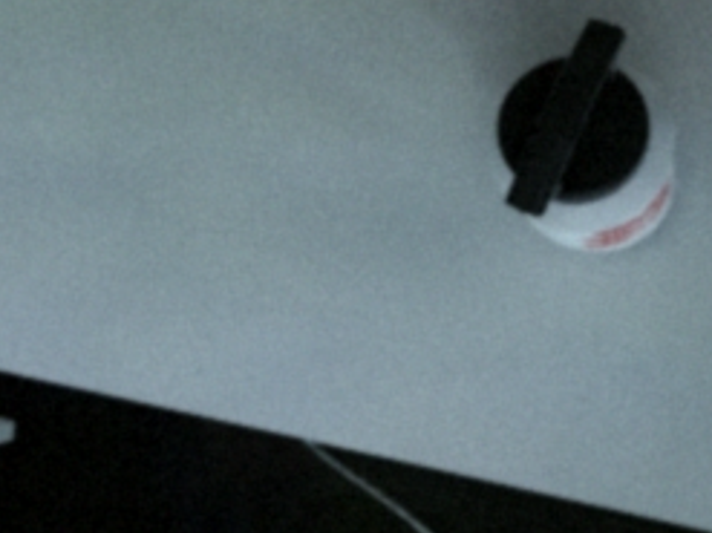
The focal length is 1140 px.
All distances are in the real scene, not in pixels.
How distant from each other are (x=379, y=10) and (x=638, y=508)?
385 mm

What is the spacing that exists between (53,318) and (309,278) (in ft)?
0.708

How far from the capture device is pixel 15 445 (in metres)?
1.860

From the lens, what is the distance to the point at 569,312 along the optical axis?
79.3cm

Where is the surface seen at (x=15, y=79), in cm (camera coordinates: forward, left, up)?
(91.0, 27.9, 15.4)

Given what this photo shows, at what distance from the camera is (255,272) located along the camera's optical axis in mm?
851

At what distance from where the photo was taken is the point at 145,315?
2.861ft

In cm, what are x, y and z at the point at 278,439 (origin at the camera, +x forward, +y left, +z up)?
(174.5, 11.9, -26.2)

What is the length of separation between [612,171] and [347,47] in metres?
0.335

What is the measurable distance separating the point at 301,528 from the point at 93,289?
933 millimetres

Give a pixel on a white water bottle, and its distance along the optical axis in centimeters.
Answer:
(566, 128), 51.7 centimeters

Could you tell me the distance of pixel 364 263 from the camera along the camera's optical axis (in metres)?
0.830

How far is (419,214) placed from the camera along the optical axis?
0.821m

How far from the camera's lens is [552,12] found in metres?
0.803

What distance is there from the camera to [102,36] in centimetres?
89.1
